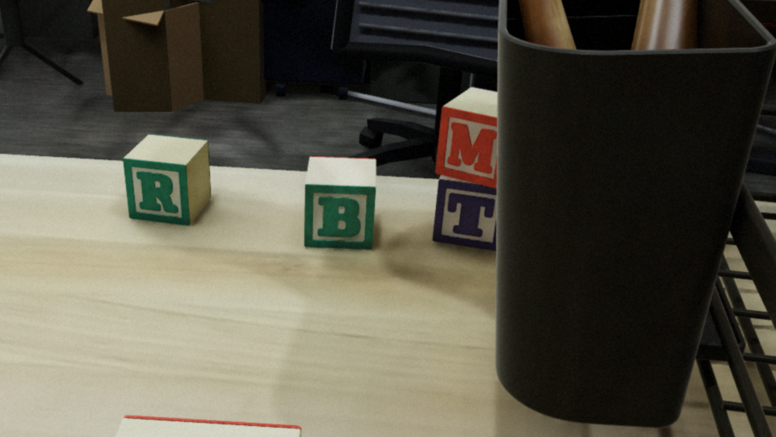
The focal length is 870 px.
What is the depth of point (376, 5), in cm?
192.8
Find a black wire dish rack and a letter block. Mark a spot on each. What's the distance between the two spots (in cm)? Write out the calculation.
Black wire dish rack: pixel (767, 274), depth ~ 16.7 cm
Letter block: pixel (341, 212), depth ~ 36.2 cm
Difference across the image ~ 7.9 cm
Depth difference = 36.2 - 16.7 = 19.5 cm
Distance = sqrt(difference across the image**2 + depth difference**2) = sqrt(7.9**2 + 19.5**2) = 21.0 cm
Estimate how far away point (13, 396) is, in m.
0.29
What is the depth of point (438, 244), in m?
0.38
